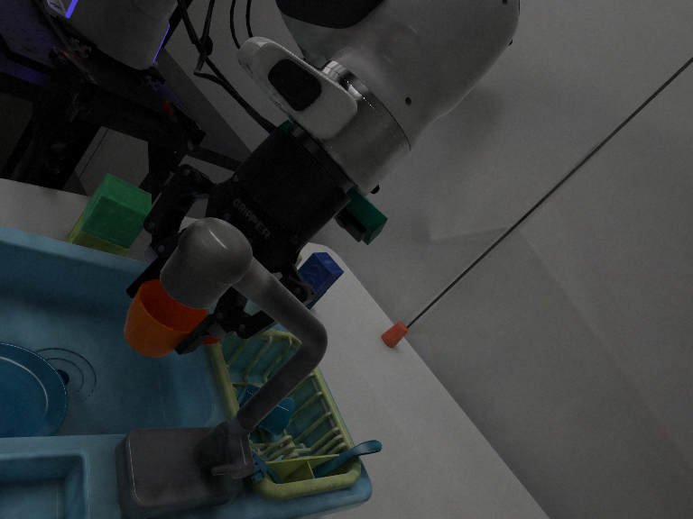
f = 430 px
Say which is more distant from the camera: the light green dish rack at [300, 485] or point [488, 416]. Tell me briefly. Answer: Point [488, 416], by depth.
I'm trying to tell which is farther from the camera, the grey toy faucet at [212, 470] or the green block at [112, 203]. Tell me briefly. Answer: That's the green block.
What is the depth value of point [473, 450]? Tell me briefly. Answer: It's about 0.876 metres away.
